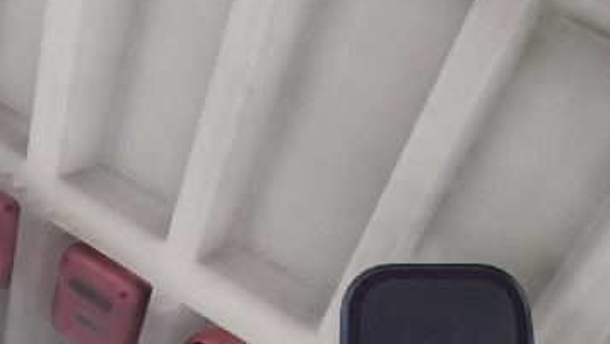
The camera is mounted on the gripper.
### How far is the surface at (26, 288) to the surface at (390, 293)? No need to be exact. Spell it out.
seventeen centimetres

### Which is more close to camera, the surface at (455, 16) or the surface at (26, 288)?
the surface at (455, 16)

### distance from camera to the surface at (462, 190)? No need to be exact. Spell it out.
sixteen centimetres

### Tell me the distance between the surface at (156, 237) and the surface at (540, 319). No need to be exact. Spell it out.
thirteen centimetres

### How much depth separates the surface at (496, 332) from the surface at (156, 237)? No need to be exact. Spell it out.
nine centimetres

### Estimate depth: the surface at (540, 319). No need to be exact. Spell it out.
fifteen centimetres

